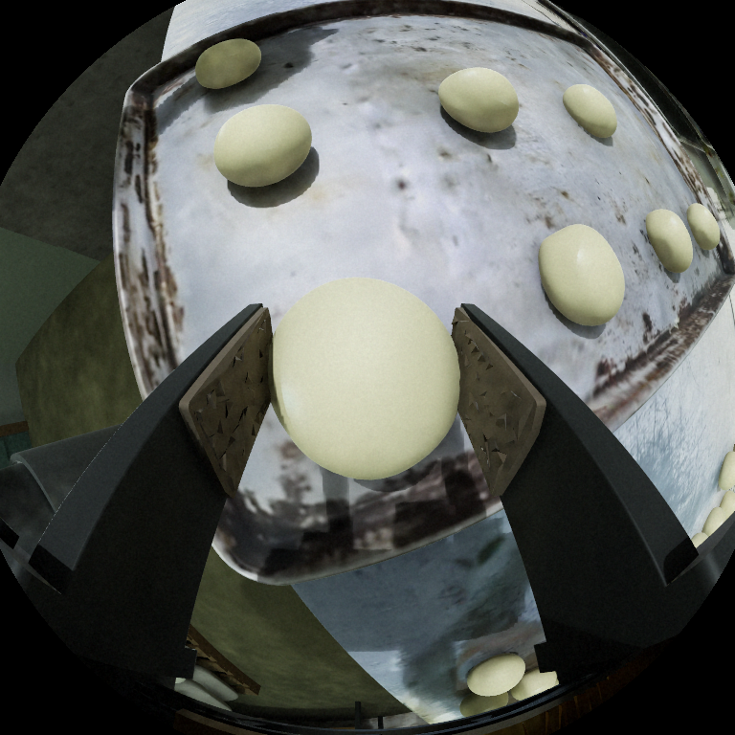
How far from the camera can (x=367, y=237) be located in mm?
137

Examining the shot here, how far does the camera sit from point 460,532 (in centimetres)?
14.7

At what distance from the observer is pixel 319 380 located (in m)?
0.062

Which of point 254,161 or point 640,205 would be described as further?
point 640,205

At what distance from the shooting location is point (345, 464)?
68mm

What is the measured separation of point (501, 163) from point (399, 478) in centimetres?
20.5

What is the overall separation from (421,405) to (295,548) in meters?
0.123

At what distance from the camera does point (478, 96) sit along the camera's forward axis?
10.6 centimetres

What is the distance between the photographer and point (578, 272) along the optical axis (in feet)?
0.366

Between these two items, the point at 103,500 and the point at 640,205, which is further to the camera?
the point at 640,205

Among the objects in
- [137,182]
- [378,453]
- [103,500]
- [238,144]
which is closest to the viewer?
[103,500]

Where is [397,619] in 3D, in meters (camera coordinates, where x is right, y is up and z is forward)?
(0.022, -0.184, 0.148)

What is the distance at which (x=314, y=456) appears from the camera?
7.1 cm

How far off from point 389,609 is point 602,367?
0.217m

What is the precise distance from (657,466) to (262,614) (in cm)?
164.3

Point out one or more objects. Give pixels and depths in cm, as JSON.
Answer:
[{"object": "raw dough ball", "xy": [363, 415], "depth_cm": 6.1}]

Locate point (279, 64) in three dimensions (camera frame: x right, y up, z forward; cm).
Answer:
(-7.5, 26.1, 13.3)

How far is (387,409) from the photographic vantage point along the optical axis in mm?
61
